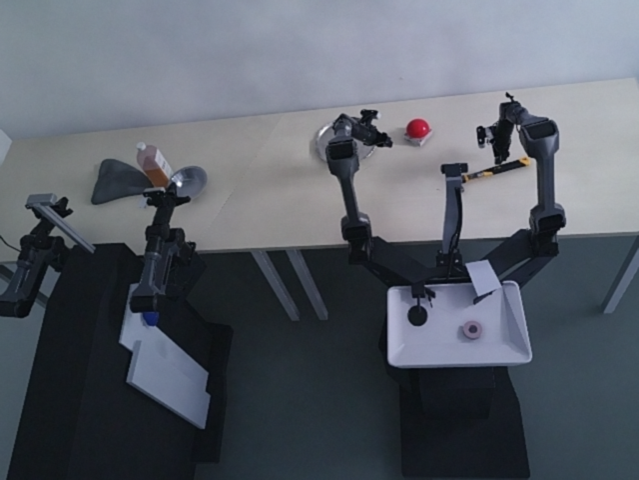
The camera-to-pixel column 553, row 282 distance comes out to 2.6m.
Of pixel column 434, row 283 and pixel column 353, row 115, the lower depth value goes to pixel column 434, row 283.
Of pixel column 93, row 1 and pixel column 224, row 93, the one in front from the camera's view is pixel column 93, row 1.
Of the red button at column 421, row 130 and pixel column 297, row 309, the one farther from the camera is pixel column 297, row 309.
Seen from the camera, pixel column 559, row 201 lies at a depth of 2.0m.
